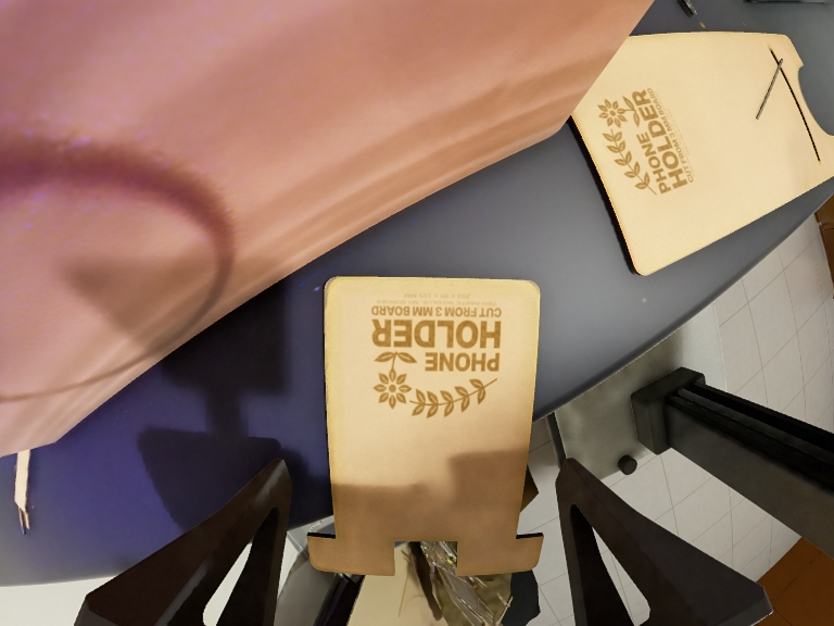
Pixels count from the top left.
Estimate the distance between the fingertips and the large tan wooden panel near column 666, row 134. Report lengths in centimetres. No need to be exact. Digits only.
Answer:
15
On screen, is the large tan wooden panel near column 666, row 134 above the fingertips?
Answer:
yes
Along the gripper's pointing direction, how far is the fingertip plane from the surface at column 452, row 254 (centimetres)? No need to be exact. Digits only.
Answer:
4
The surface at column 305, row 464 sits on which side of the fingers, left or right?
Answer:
left
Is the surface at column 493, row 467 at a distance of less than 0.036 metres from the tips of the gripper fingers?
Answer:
yes
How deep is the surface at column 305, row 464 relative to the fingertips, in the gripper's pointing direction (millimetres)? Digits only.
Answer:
9
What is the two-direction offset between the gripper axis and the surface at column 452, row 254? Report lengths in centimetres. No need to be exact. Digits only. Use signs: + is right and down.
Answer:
1, -6
